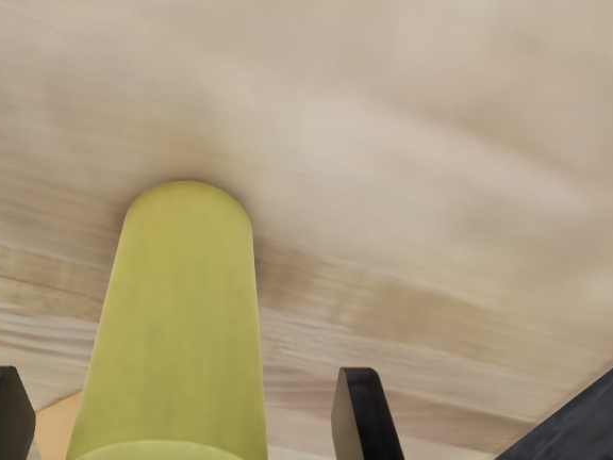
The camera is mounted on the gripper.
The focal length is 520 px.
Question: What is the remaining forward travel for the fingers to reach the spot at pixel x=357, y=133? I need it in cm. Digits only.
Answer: 5.0

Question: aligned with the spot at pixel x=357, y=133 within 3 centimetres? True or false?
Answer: false

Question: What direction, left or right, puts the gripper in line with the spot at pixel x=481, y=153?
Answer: right

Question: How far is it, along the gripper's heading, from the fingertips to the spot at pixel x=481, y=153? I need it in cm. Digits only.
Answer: 5.0

